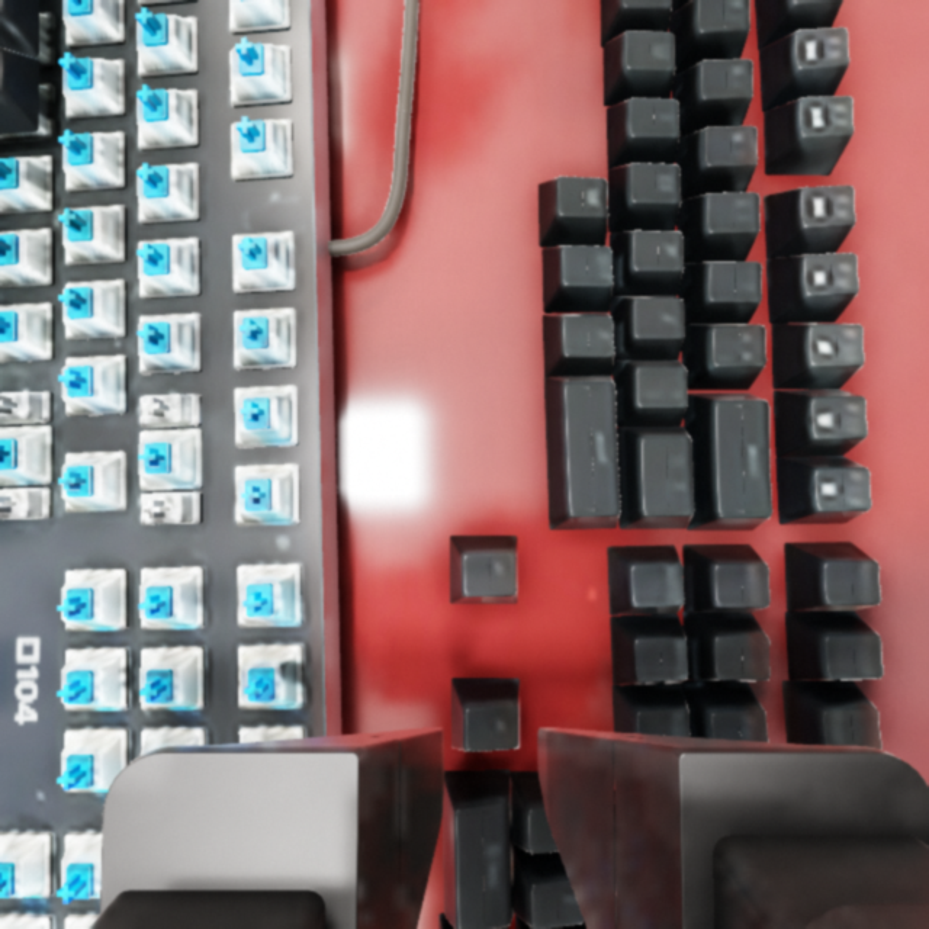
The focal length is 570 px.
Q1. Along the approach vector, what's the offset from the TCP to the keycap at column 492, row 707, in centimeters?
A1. 1.0 cm

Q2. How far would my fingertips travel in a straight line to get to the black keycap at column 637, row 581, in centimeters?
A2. 5.4 cm

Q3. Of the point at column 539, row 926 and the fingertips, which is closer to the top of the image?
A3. the fingertips

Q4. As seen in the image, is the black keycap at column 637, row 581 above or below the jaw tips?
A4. above

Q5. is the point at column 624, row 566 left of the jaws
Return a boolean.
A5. false

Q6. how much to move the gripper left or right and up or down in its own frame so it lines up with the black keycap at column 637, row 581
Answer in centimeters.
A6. right: 3.8 cm; up: 3.6 cm

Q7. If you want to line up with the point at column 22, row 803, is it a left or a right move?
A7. left

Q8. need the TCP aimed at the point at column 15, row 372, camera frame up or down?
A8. up

